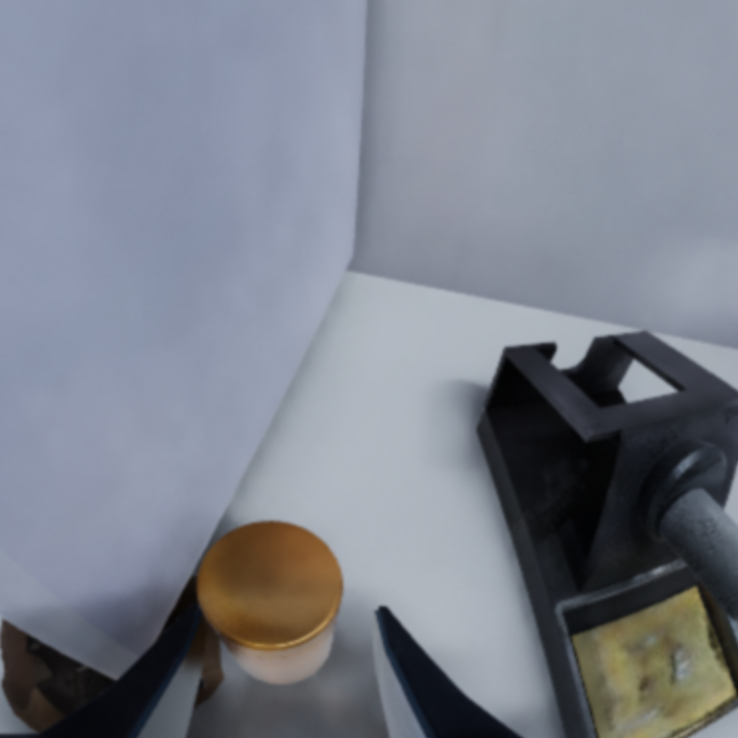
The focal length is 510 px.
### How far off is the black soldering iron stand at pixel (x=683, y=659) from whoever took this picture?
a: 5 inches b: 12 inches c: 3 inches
a

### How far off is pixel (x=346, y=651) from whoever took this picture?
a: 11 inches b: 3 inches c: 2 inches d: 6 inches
d

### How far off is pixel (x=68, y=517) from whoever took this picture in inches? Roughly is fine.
3 inches

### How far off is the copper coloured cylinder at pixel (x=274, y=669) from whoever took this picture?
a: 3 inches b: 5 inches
b

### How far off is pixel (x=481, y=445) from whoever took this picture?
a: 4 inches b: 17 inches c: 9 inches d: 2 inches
c

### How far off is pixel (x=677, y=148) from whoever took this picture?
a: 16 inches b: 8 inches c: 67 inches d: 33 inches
b

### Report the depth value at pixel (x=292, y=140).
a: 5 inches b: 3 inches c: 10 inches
a

